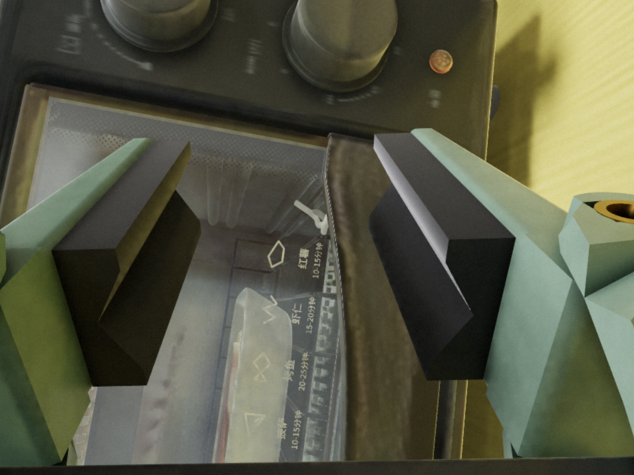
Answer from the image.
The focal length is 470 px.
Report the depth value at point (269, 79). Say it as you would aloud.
One hundred sixty-six millimetres.
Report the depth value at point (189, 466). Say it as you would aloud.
Twenty-five millimetres.
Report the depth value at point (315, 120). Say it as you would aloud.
One hundred sixty-eight millimetres.
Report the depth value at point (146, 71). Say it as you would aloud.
One hundred fifty-seven millimetres.
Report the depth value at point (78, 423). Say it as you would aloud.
Fifty-six millimetres.
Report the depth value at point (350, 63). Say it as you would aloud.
One hundred fifty-eight millimetres.
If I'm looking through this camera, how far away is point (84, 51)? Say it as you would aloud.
One hundred fifty-three millimetres.
